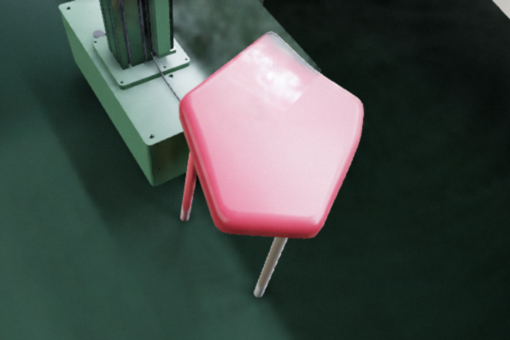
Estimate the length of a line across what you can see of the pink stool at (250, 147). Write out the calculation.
Actual size ≈ 30.7 cm
Edges: (188, 92), (327, 215)
Apparent size = √((327 − 188)² + (215 − 92)²) = 186 px
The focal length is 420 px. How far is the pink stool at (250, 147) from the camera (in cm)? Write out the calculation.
Distance from the camera = focal length × actual size / apparent size = 420 × 30.7 / 186 = 69.3 cm
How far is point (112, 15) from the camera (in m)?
0.888
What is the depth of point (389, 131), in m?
1.377
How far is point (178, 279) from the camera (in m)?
1.041
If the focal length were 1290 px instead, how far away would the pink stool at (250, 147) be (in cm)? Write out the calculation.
Distance from the camera = focal length × actual size / apparent size = 1290 × 30.7 / 186 = 212.9 cm
